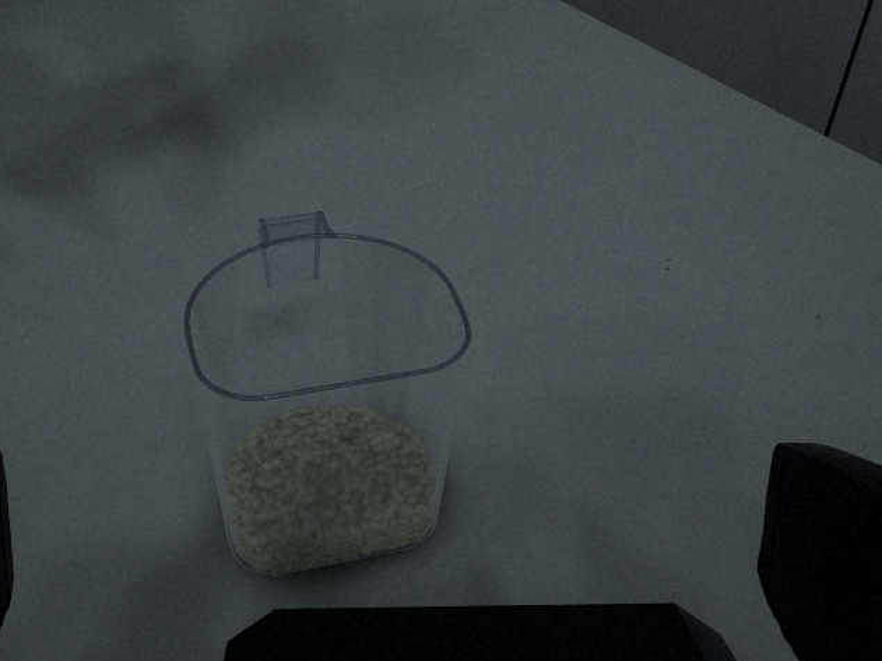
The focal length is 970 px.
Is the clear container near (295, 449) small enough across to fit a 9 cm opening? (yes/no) yes
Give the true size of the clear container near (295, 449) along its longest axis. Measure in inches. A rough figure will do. Maybe 4 in.
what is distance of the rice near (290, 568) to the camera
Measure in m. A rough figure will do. Looks like 0.27 m.
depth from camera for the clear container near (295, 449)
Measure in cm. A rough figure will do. That's 24 cm.
